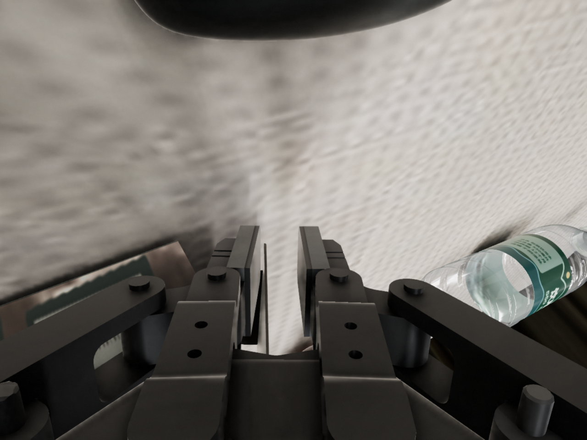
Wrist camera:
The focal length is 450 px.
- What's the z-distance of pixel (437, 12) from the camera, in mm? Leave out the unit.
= 147
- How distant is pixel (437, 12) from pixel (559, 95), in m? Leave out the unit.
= 0.133
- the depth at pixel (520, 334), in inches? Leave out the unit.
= 3.7
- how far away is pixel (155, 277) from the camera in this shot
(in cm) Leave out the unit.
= 11.5
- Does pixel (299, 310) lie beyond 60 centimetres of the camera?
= no
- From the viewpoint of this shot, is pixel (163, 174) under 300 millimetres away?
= yes
